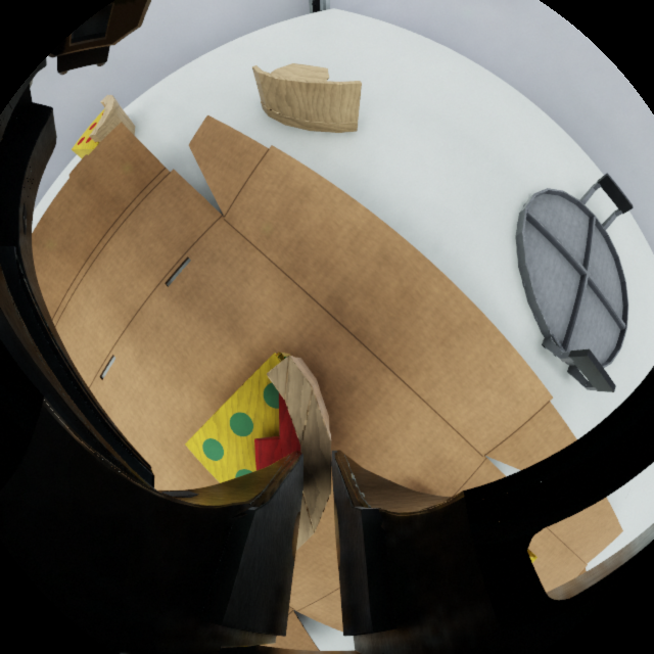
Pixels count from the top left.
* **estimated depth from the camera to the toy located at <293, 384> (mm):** 103
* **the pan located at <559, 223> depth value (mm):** 166
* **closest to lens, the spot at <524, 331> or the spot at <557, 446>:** spot at <557, 446>
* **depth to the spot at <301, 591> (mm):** 132
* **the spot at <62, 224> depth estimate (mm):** 121
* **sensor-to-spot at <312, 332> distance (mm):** 157
